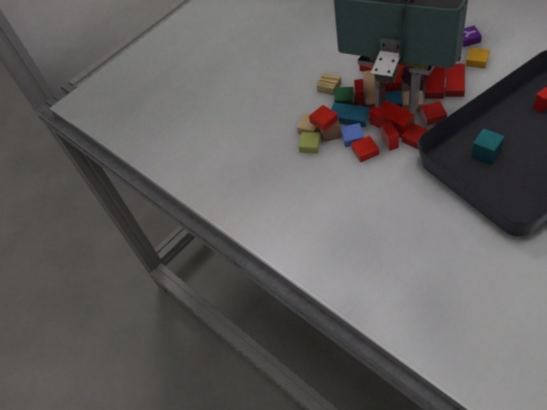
further back: the teal cube @ column 493, row 144 or the striped wood block @ column 324, row 82	The striped wood block
foreground pick, point column 104, row 271 vs the red rectangular block @ column 456, row 85	The red rectangular block @ column 456, row 85
the teal cube @ column 493, row 144 / point column 163, row 280 distance	0.982 metres
